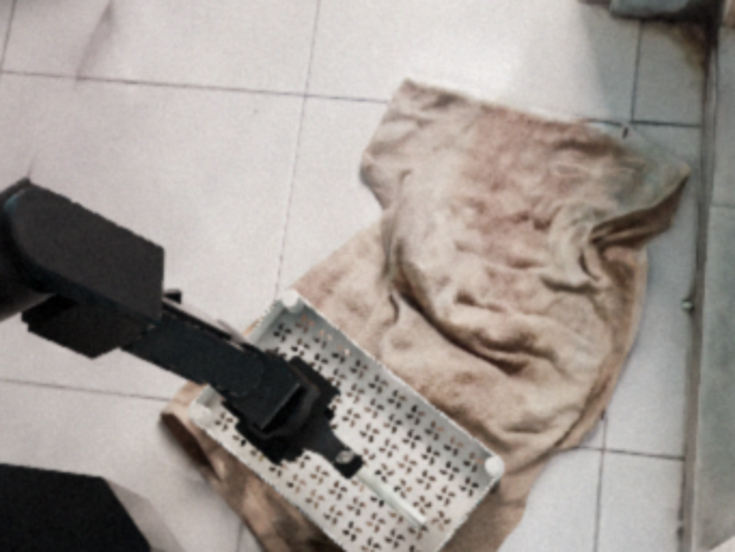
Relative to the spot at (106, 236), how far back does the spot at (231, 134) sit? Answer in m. 0.57 metres
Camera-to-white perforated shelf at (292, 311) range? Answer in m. 1.71 metres
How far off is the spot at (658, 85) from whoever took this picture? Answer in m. 1.79 metres
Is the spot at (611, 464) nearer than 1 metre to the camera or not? nope
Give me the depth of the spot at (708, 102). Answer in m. 1.76 metres
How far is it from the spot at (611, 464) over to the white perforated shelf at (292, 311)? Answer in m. 0.40 metres
